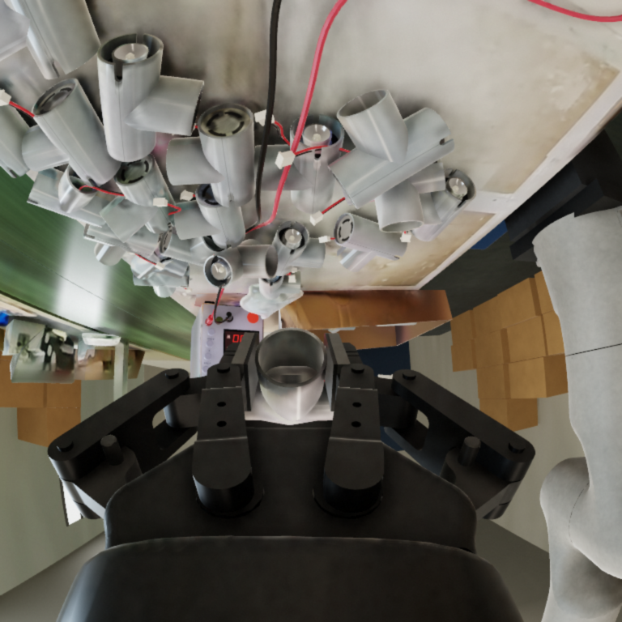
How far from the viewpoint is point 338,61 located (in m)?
0.134

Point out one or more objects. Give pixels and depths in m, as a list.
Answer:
- grey housing [379,129]: 0.146 m

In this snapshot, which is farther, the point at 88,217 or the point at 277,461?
the point at 88,217

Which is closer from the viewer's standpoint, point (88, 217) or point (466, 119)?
point (466, 119)

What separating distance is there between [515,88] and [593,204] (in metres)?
0.171

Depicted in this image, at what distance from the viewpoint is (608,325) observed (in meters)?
0.217

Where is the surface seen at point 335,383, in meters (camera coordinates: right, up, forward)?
(0.010, -0.029, 0.124)

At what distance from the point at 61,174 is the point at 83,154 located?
0.227 ft

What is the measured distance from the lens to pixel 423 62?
13.1 cm

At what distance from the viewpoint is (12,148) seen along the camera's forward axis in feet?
0.390

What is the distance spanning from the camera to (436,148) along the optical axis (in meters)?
0.158

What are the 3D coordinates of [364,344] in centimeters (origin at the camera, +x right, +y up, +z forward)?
(13.5, -8.5, 80.3)

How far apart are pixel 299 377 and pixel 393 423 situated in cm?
6.3

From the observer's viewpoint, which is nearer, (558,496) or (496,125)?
(496,125)

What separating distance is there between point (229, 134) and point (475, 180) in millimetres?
204

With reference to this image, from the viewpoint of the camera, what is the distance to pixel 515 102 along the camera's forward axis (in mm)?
145

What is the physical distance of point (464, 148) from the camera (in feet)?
0.650

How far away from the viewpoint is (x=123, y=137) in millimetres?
136
